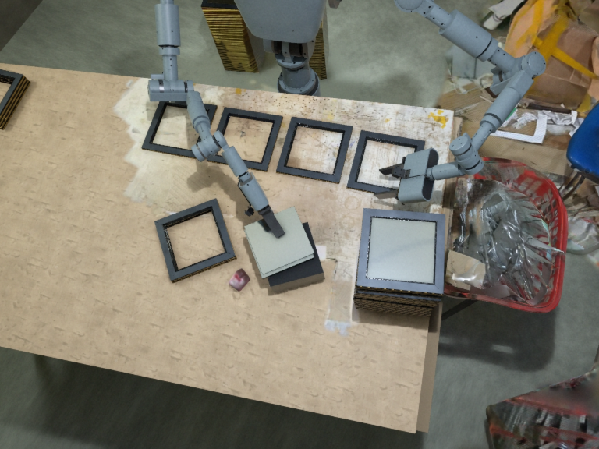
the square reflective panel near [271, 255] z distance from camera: 1.48 meters
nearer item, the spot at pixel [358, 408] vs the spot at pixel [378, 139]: The spot at pixel [358, 408]
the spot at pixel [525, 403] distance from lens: 2.03 meters
